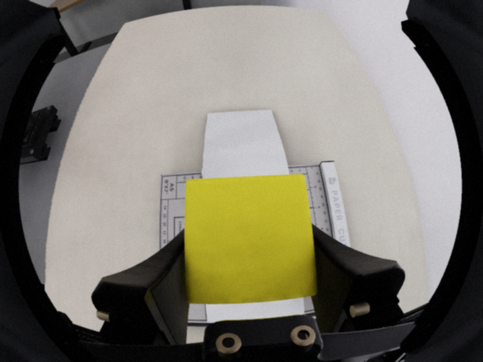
narrower than 10 cm, the yellow cube? Reply YES or NO. YES
